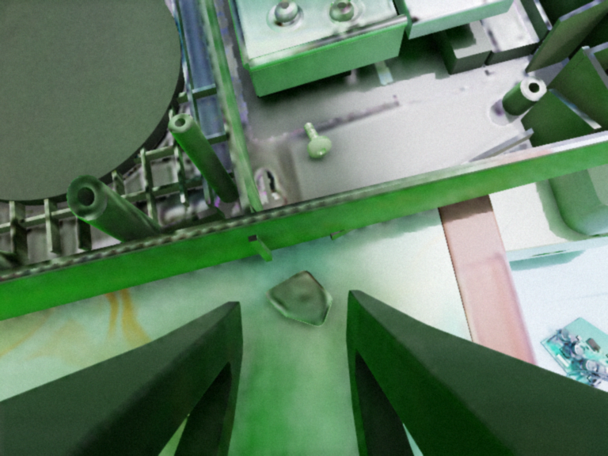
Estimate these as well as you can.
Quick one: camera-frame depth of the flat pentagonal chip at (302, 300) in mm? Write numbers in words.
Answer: one hundred seven millimetres
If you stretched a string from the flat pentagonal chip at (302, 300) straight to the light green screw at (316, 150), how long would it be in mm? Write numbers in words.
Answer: forty-five millimetres
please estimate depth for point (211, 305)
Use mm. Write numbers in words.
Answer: one hundred thirteen millimetres
